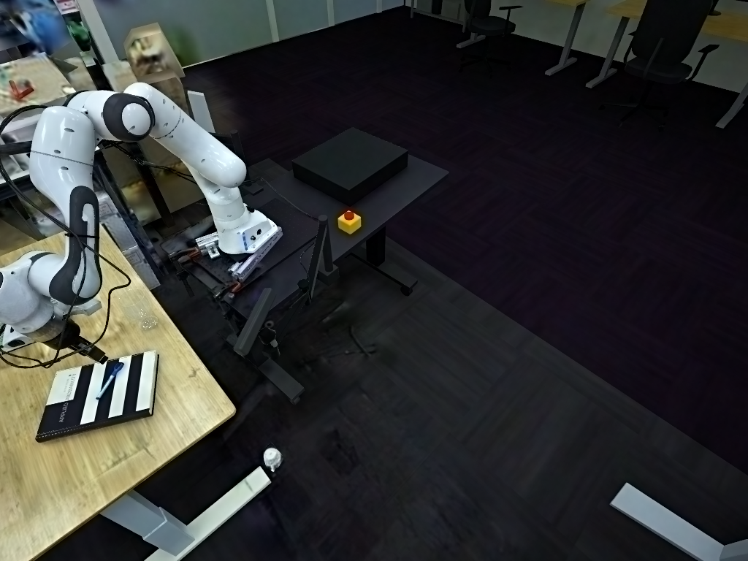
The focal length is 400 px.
How long is the glass at (136, 308) at its longest point? about 0.15 m
How far is the black box at (350, 158) from the glass at (136, 308)? about 1.08 m
